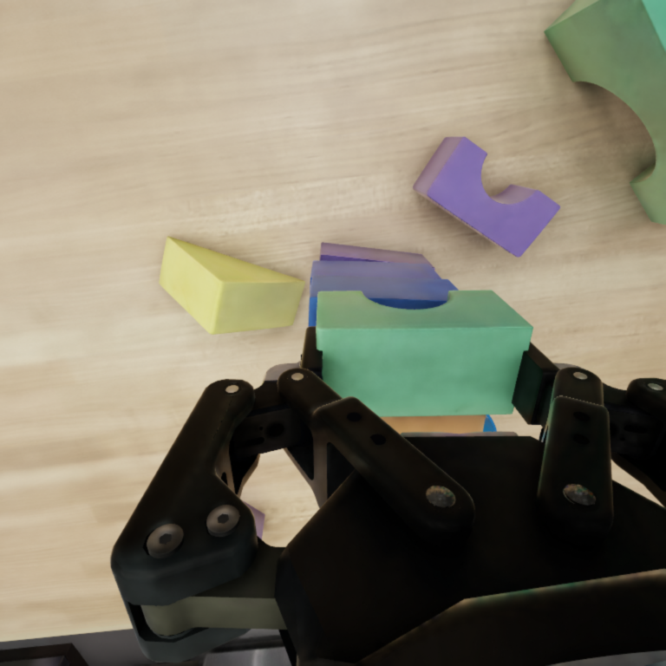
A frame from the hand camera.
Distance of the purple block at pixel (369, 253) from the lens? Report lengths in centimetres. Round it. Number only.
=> 27
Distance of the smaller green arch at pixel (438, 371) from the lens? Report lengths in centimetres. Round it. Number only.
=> 14
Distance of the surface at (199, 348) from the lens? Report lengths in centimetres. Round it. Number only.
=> 32
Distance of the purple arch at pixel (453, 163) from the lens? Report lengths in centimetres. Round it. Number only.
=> 23
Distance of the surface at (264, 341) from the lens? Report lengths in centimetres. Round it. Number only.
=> 32
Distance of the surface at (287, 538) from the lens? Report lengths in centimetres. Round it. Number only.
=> 41
